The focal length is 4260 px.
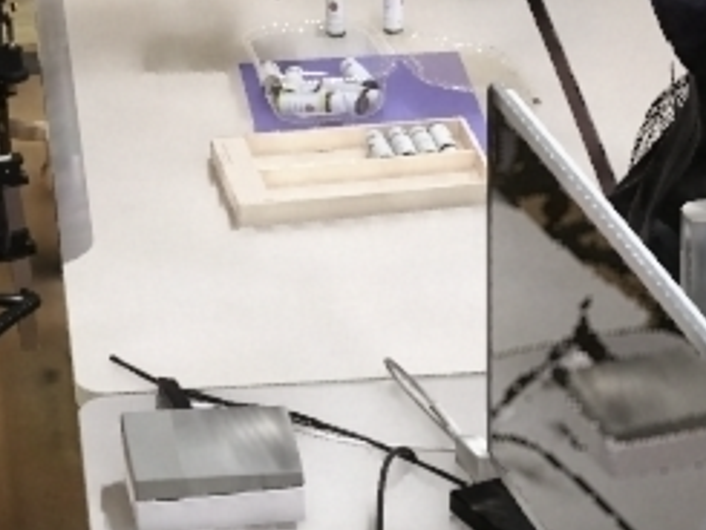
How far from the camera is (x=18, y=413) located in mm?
5751

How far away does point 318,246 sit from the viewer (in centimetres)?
450.6

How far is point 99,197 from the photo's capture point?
15.185 feet

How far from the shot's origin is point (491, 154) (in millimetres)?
3744

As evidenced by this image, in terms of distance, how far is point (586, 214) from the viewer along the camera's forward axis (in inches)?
137.39

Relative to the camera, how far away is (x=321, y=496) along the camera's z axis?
4.00 m

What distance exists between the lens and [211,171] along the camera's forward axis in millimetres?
4689

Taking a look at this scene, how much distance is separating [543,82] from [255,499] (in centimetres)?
111.0

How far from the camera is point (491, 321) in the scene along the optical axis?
3814mm

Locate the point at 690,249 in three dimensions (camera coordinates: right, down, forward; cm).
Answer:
(28.1, -1.3, 355.1)

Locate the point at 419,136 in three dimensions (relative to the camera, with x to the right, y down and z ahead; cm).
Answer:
(7.3, -14.1, 470.0)

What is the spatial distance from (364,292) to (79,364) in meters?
0.33
